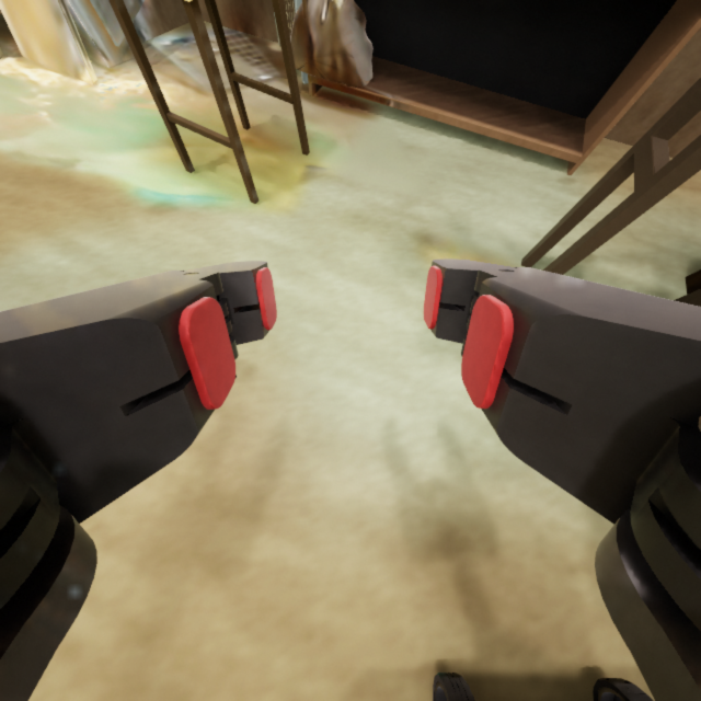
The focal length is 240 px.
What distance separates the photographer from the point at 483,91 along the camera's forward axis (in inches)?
47.09

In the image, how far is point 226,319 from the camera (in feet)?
0.386

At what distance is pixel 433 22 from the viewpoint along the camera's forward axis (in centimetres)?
109.6

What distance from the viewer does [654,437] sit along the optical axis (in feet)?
0.144

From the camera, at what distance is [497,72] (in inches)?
45.04

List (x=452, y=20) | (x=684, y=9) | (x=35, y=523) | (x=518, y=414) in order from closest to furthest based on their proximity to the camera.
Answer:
1. (x=35, y=523)
2. (x=518, y=414)
3. (x=684, y=9)
4. (x=452, y=20)

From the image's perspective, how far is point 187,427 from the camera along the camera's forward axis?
0.226 feet

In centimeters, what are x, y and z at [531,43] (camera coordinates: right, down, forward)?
(77.1, -130.7, 103.8)

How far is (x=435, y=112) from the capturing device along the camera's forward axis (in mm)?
1108

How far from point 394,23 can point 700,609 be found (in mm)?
1927

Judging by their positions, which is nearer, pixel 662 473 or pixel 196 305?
pixel 662 473

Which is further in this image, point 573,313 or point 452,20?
point 452,20

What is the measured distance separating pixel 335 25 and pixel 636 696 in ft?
6.904

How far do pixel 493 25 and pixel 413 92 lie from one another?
36.9 cm

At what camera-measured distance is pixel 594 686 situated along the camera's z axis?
1.604 ft

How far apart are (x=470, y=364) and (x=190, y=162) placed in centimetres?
134.0

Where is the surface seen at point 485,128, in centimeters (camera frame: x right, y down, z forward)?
(60.3, -98.8, 108.7)

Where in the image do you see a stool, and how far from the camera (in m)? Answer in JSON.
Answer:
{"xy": [226, 114], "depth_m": 0.707}
